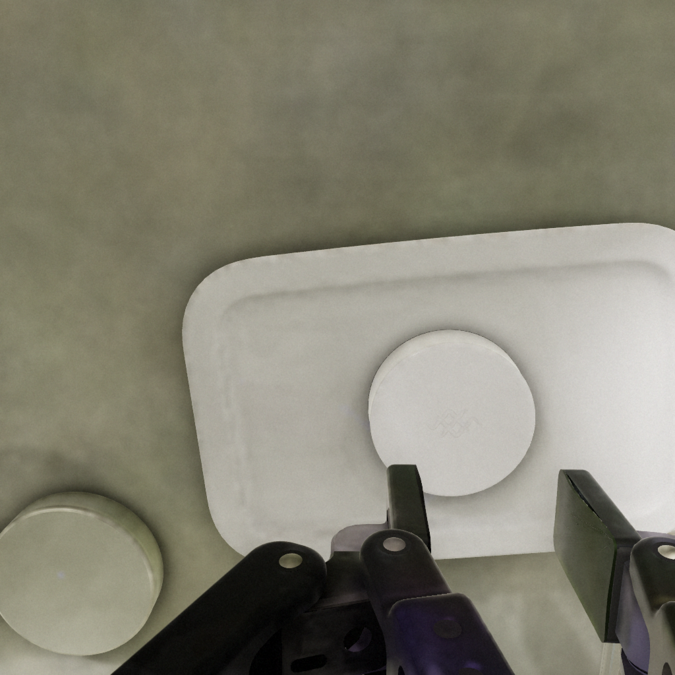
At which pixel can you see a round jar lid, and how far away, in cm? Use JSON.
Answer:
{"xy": [101, 581], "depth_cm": 25.0}

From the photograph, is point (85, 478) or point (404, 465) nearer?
point (404, 465)

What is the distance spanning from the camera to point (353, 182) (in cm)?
22.5

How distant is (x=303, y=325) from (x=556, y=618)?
160mm

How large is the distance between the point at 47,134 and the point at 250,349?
0.101 meters

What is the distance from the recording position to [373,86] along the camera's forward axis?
21.8 cm

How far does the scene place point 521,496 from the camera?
21.9 centimetres

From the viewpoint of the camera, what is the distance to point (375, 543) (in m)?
0.119

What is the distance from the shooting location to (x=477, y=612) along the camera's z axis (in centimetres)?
9.3

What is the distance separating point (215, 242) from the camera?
0.232m

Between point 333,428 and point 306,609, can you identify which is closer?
point 306,609

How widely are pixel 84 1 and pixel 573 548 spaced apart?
21.4cm

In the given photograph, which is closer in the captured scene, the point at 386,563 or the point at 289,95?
the point at 386,563

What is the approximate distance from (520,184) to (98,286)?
150mm

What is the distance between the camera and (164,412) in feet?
0.813

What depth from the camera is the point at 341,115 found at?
0.722 feet

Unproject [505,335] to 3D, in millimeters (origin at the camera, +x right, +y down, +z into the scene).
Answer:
(52, -1, 207)

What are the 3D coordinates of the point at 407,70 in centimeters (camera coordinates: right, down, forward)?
(2.3, -8.6, 21.6)
